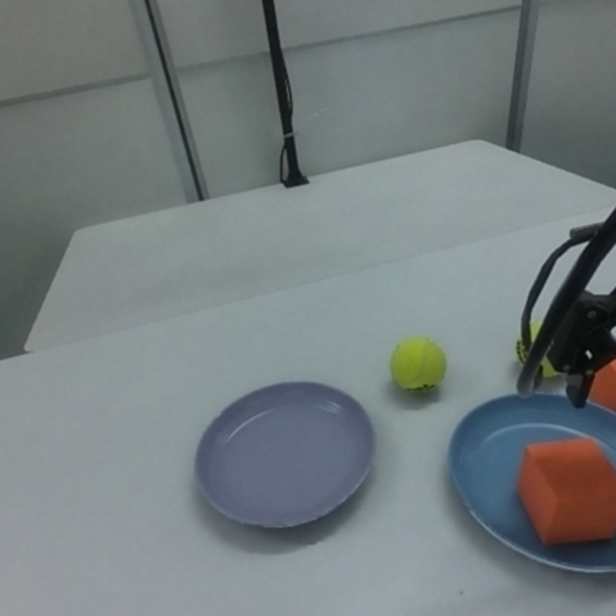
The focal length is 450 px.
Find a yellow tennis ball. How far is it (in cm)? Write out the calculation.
Location: (414, 358)
Endpoints: (391, 359), (446, 371)
Span in the image = sqrt((446 - 391)**2 + (371 - 359)**2) = 56 px
Physical span ~ 6.6 cm
Depth = focal length * physical span / span in the image = 450 * 6.6 / 56 = 53.0 cm
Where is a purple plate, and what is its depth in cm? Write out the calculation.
Location: (293, 461)
Endpoints: (197, 483), (374, 424)
Span in the image = sqrt((374 - 197)**2 + (483 - 424)**2) = 187 px
Physical span ~ 19.8 cm
Depth = focal length * physical span / span in the image = 450 * 19.8 / 187 = 47.6 cm
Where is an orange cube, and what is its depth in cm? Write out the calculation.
Location: (575, 506)
Endpoints: (568, 439), (580, 541)
Span in the image = sqrt((580 - 568)**2 + (541 - 439)**2) = 103 px
Physical span ~ 8.5 cm
Depth = focal length * physical span / span in the image = 450 * 8.5 / 103 = 37.1 cm
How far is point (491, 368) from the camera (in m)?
0.587
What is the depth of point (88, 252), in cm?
108.4
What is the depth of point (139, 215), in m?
1.249
